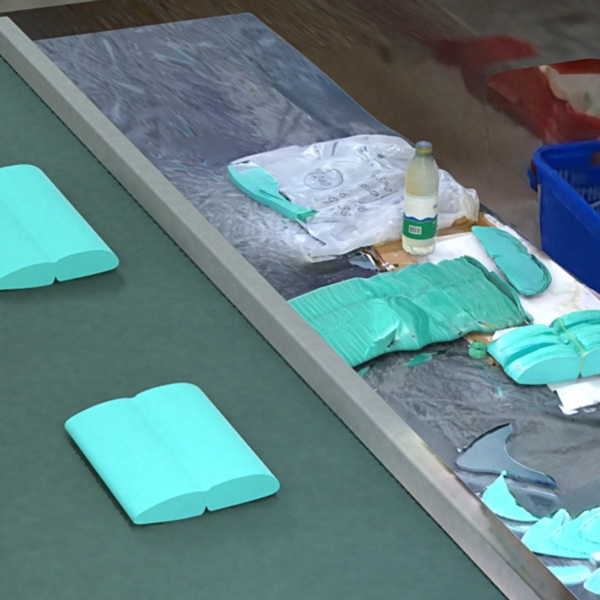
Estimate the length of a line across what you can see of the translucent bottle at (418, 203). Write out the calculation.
True size ≈ 6.3 cm
Endpoints: (403, 203), (437, 204)
Apparent size = √((437 - 403)² + (204 - 203)²) = 34 px
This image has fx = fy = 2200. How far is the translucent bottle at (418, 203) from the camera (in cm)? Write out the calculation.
Depth = focal length · true size / apparent size = 2200 · 6.3 / 34 = 407.6 cm
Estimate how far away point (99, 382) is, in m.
3.75
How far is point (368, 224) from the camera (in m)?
4.28
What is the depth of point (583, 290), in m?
4.07
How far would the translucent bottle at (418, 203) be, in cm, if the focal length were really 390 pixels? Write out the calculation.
Depth = focal length · true size / apparent size = 390 · 6.3 / 34 = 72.3 cm
